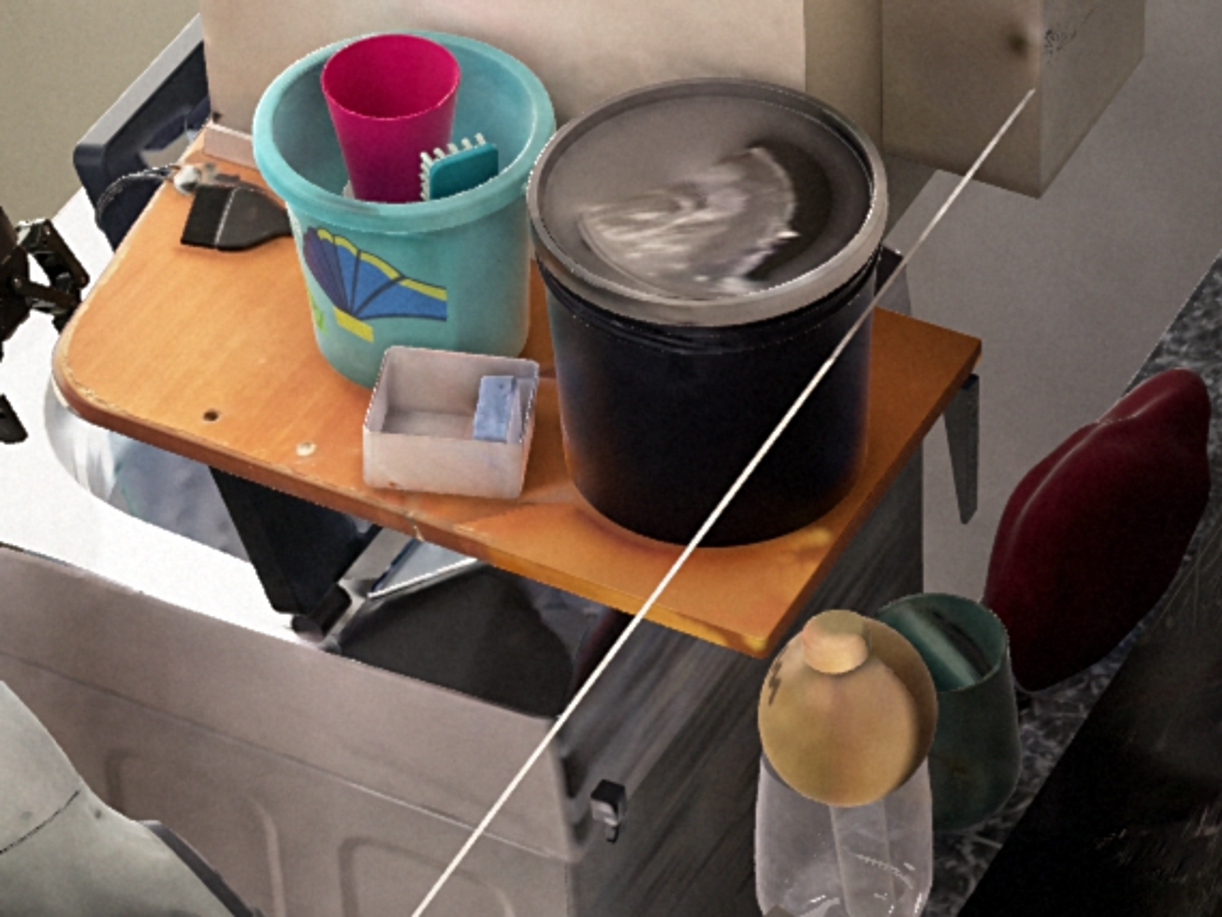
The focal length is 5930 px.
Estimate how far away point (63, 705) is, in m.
4.535
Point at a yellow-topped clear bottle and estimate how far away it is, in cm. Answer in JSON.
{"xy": [894, 696], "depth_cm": 410.2}
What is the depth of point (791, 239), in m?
3.709
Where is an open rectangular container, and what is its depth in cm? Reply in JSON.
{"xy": [434, 411], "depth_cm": 389.8}
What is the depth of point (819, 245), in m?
3.705
